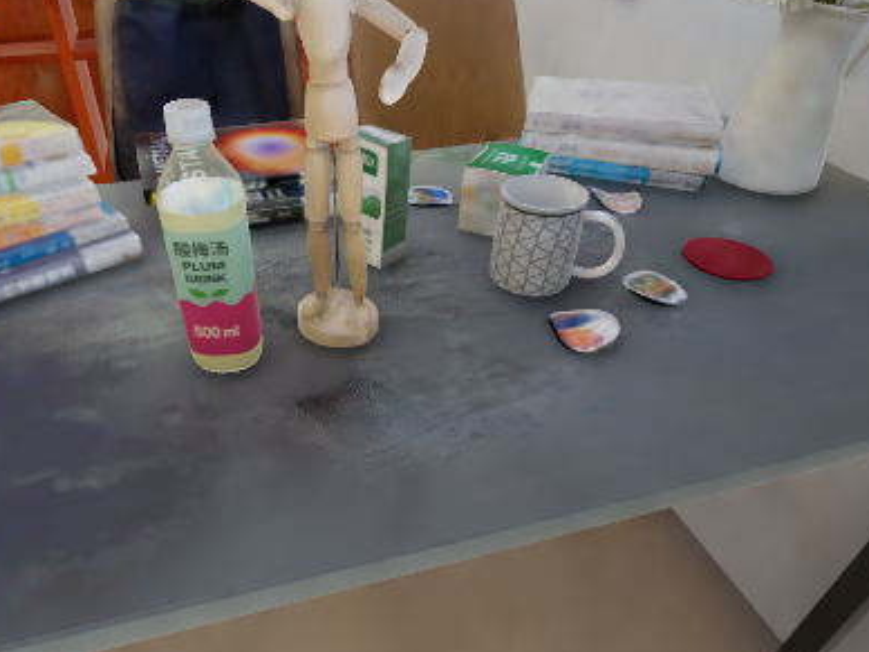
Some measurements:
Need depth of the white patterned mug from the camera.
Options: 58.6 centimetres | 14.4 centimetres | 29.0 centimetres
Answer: 58.6 centimetres
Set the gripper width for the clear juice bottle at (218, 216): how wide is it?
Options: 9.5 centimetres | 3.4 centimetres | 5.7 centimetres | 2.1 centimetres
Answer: 5.7 centimetres
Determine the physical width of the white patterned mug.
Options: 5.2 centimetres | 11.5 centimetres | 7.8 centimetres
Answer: 11.5 centimetres
